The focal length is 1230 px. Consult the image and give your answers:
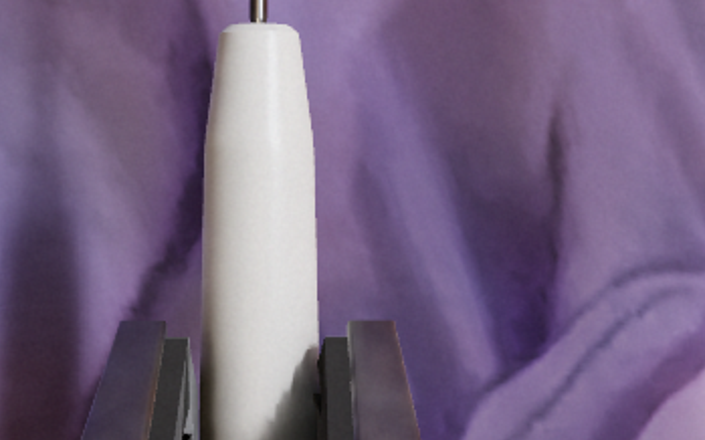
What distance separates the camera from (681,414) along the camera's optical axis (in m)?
0.176

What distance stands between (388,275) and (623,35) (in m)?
0.046

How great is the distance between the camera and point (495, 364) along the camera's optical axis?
0.168m

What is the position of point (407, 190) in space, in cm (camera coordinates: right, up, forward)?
(0.7, 0.4, 15.8)

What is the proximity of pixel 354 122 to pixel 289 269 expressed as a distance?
2.06 inches

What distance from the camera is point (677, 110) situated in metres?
0.172

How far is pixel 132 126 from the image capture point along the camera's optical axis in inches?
5.78

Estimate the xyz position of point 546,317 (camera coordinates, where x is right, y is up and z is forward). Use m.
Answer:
(0.026, -0.013, 0.169)

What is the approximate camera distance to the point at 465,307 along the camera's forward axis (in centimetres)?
16.4

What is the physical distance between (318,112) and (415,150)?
0.048 ft

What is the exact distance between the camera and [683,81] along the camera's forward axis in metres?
0.172

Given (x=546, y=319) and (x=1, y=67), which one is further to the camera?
(x=546, y=319)

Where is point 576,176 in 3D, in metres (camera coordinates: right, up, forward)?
(0.030, 0.006, 0.166)

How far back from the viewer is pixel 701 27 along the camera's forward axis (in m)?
0.173

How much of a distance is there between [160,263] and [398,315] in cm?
3.2

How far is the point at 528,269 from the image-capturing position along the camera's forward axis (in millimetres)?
168

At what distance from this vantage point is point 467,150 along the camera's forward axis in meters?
0.161

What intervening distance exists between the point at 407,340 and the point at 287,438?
2.30 inches

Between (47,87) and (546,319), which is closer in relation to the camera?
(47,87)

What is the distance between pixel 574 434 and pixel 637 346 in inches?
0.60
